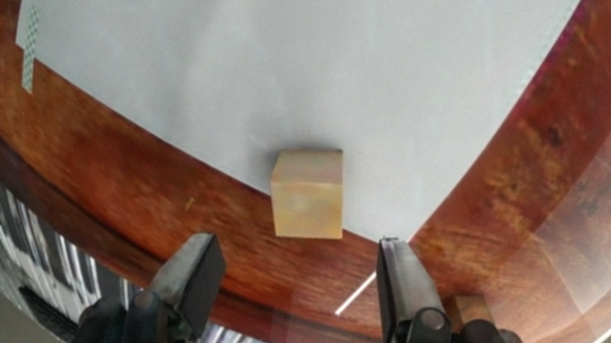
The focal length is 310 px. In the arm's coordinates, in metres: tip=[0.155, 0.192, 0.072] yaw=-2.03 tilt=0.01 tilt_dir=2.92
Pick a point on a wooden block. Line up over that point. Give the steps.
Wooden block: pixel (310, 201)
Where the gripper would land: (303, 215)
Error right in the picture ≈ 0.003 m
Error up in the picture ≈ 0.007 m
Picture right, in the arm's axes = (cos(yaw), sin(yaw)) = (cos(-2.03), sin(-2.03)) = (-0.443, -0.896)
Picture up, in the arm's axes = (-sin(yaw), cos(yaw)) = (0.896, -0.443)
Move = error right * picture right + error up * picture up = 0.003 * (-0.443, -0.896) + 0.007 * (0.896, -0.443) = (0.005, -0.006) m
Goal = tip + move = (0.155, 0.192) + (0.005, -0.006) = (0.160, 0.186) m
Distance to move = sqrt(0.005^2 + (-0.006)^2) = 0.008 m
Lined up to begin with (within 0.02 m)? 0.008 < 0.02, so yes
